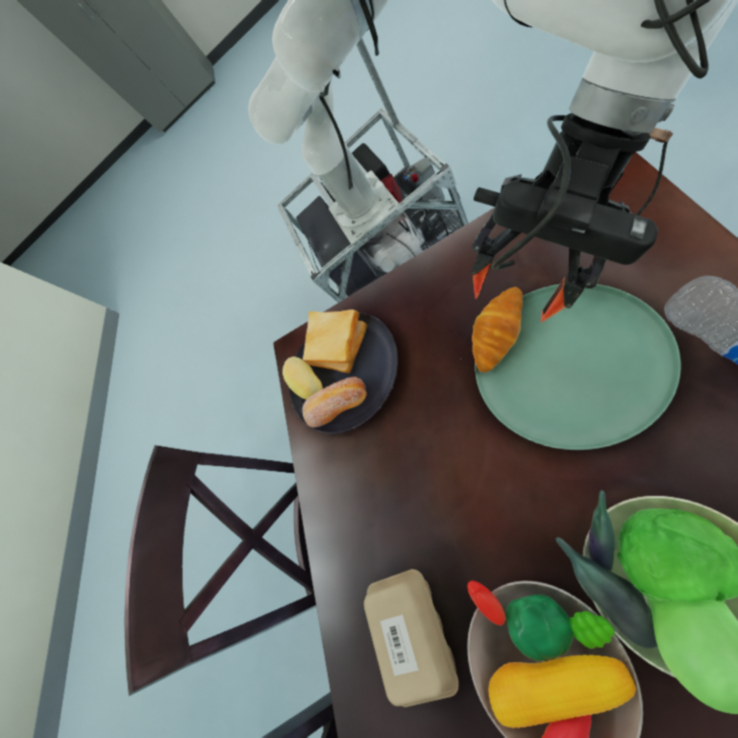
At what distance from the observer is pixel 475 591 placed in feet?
1.332

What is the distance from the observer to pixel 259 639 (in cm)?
142.9

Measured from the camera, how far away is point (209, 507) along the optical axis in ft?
2.484

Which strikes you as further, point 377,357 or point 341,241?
point 341,241

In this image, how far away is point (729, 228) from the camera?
3.693 ft

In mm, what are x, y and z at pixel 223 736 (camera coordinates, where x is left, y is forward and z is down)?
(585, 1367, 1476)

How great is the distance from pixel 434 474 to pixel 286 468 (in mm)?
500

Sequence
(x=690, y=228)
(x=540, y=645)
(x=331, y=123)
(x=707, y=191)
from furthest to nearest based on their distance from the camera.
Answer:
(x=707, y=191)
(x=331, y=123)
(x=690, y=228)
(x=540, y=645)

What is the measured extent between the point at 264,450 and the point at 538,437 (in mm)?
1511

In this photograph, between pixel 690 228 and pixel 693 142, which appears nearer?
pixel 690 228

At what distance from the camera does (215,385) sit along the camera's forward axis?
6.904ft

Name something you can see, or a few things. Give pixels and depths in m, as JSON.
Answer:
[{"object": "yellow toy food", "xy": [536, 682], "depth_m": 0.368}, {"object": "dark wooden chair", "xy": [156, 536], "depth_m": 0.667}, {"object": "croissant", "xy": [503, 334], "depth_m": 0.533}, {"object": "toy cabbage", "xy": [685, 557], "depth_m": 0.327}, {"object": "light green toy vegetable", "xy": [703, 658], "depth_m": 0.291}, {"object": "beige box-shaped container", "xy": [397, 611], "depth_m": 0.460}]

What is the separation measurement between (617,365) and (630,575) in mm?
270

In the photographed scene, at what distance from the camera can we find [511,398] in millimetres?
544

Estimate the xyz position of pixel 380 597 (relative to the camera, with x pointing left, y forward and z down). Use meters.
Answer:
(-0.015, 0.476, 0.319)

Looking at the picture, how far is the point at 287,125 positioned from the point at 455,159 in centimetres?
128.7

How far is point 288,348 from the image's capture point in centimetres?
82.5

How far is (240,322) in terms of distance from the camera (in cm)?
219.4
